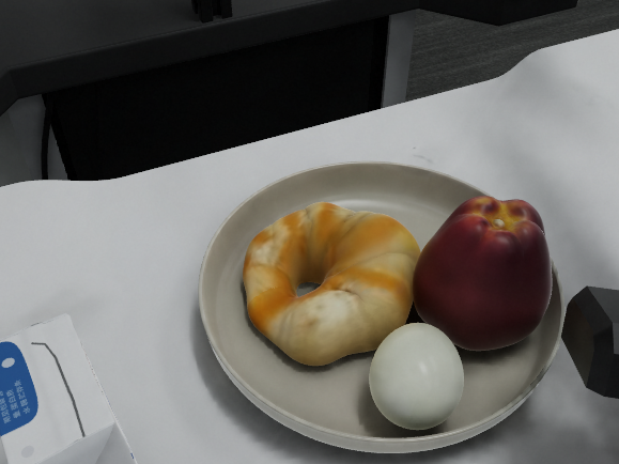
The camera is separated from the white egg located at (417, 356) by 34.0 centimeters.
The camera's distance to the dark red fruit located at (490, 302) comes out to 36.1 centimeters.
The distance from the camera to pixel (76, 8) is 65.3 centimeters.
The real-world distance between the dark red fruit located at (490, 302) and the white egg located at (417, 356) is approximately 5.2 centimeters.
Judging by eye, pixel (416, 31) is 214.0 centimeters from the camera.
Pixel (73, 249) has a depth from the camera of 46.2 centimeters.
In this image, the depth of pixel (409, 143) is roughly 54.3 centimeters.
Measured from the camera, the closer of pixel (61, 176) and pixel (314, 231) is pixel (314, 231).
